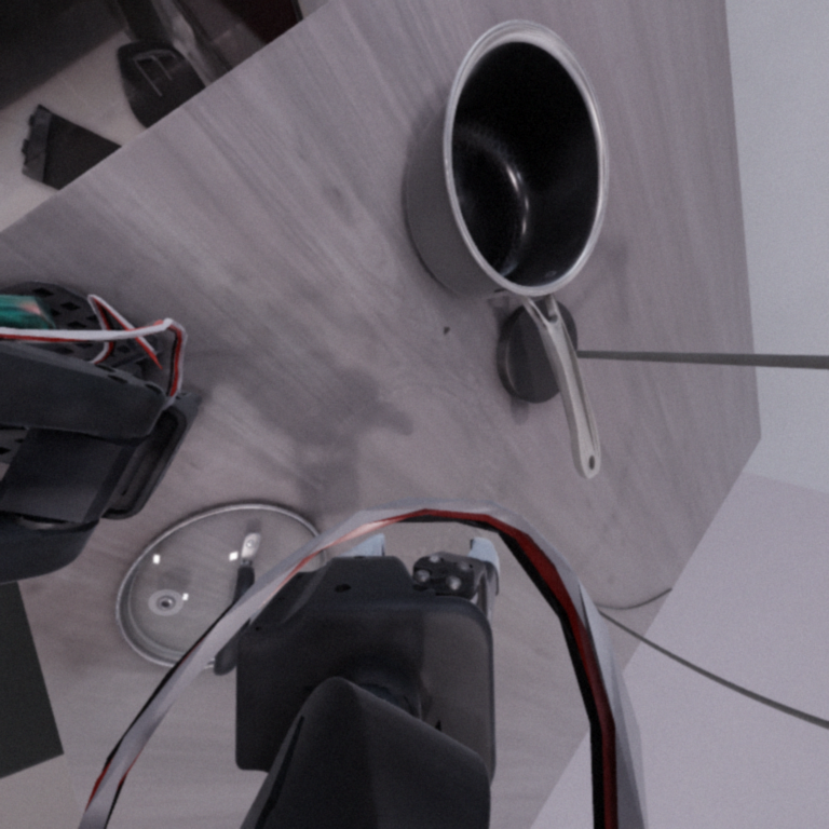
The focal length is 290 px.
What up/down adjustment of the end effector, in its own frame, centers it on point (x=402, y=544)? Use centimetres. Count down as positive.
+6.4

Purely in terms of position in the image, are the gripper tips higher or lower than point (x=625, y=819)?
higher

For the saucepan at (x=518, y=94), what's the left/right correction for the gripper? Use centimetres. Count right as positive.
+8.4

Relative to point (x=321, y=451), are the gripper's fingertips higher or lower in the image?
lower

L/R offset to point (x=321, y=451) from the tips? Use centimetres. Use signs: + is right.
-7.8

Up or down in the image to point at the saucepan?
up

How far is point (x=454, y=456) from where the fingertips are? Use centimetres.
16.4

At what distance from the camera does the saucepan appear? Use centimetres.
21.9

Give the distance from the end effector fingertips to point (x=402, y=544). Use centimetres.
16.1

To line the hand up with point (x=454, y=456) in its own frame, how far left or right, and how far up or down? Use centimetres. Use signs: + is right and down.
[+5.0, -3.3]

